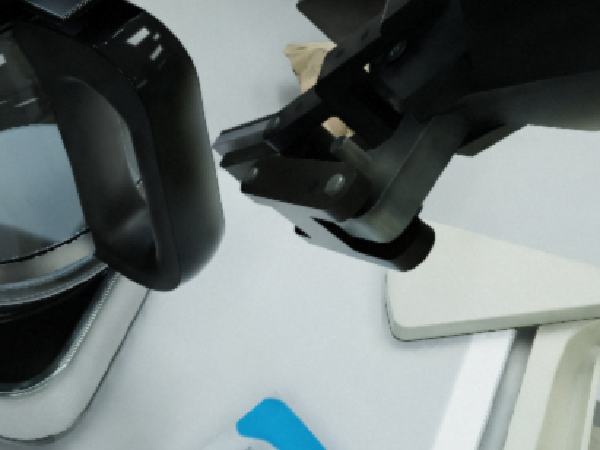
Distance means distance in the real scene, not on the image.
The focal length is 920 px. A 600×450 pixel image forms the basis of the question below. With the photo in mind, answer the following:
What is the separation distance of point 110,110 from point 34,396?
5.11 inches

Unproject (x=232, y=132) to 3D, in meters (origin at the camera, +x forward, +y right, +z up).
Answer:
(0.279, -0.020, 0.028)

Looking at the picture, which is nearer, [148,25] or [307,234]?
[307,234]

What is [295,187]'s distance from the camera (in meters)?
0.210

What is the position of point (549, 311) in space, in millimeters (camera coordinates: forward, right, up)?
(461, 123, -43)

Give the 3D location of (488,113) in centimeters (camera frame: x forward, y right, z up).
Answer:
(19.4, 3.9, 2.3)

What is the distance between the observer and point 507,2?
0.557 ft

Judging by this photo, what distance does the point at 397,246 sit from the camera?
19.9 cm

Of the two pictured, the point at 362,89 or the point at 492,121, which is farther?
the point at 362,89

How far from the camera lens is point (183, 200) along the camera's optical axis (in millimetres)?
348

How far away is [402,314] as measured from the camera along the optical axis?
18.13 inches

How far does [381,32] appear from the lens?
212 millimetres

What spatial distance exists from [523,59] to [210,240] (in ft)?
0.721

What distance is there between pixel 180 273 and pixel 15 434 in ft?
0.389

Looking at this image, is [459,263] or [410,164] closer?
[410,164]

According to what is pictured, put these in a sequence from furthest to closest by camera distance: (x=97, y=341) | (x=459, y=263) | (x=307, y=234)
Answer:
(x=459, y=263) > (x=97, y=341) > (x=307, y=234)

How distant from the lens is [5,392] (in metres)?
0.393

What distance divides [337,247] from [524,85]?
0.209 ft

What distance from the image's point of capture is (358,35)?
0.224 meters

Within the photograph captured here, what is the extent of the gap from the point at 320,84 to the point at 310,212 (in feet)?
0.134

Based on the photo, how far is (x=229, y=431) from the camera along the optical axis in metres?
0.417

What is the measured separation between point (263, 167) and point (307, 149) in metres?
0.014

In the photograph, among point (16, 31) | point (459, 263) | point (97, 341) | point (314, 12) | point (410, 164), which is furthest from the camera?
point (459, 263)
